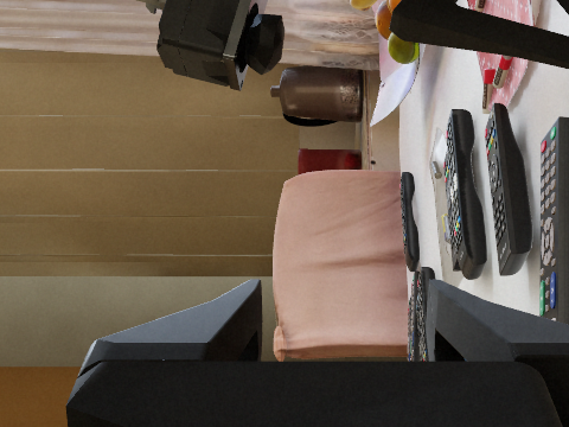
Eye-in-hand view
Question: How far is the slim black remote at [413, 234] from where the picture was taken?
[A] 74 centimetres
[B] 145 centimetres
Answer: B

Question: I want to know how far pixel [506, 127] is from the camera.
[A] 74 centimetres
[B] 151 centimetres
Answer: A

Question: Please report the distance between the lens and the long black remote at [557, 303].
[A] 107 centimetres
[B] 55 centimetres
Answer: B

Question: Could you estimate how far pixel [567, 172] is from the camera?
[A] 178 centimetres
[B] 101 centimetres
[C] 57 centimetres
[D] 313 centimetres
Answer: C

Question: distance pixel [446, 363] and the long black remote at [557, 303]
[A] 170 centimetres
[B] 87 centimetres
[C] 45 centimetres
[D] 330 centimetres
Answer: C

